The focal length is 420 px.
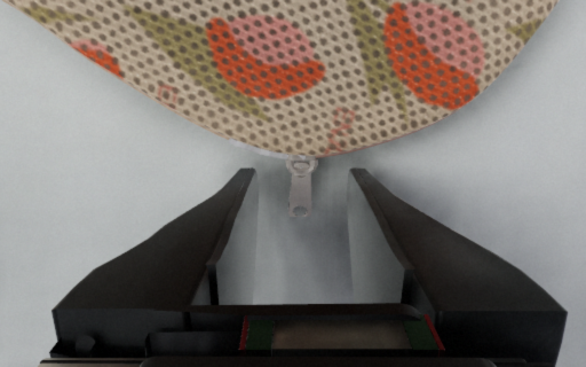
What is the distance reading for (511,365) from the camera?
0.064 m

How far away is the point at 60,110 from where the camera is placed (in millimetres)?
154

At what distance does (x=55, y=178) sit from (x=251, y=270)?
8.9 cm

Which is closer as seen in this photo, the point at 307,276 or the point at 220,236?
the point at 220,236

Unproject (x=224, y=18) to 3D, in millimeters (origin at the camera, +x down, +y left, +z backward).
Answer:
(-47, 19, -119)

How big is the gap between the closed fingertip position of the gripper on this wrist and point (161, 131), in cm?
5.9

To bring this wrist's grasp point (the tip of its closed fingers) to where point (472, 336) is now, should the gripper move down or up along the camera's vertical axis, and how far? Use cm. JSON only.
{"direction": "down", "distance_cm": 1.9}

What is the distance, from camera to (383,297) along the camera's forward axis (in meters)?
0.095

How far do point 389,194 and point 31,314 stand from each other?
0.155 meters

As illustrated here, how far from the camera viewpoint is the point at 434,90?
12.7 cm

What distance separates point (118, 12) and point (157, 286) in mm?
83

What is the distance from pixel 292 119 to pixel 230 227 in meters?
0.046

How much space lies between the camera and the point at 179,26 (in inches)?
4.71

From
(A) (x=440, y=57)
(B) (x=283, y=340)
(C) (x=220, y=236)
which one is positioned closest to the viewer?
(B) (x=283, y=340)

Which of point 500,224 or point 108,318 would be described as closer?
point 108,318

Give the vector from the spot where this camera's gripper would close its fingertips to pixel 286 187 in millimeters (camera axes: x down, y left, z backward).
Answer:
(-5, 6, -10)

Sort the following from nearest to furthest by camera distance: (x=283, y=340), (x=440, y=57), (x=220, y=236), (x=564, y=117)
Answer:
1. (x=283, y=340)
2. (x=220, y=236)
3. (x=440, y=57)
4. (x=564, y=117)

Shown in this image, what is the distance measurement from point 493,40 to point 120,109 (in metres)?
0.127

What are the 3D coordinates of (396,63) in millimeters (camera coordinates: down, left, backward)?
(-35, -31, -123)

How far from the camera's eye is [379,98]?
127 mm

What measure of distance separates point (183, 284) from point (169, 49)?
7.6 centimetres

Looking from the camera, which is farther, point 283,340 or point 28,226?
point 28,226

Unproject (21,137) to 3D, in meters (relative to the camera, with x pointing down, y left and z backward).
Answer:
(-0.017, 0.102, -0.156)

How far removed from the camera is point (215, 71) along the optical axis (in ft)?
0.408

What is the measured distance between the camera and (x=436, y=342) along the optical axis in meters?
0.062

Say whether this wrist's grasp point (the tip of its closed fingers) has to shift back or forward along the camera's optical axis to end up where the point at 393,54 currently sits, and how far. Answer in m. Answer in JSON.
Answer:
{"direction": "back", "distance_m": 0.027}

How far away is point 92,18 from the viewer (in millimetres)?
119
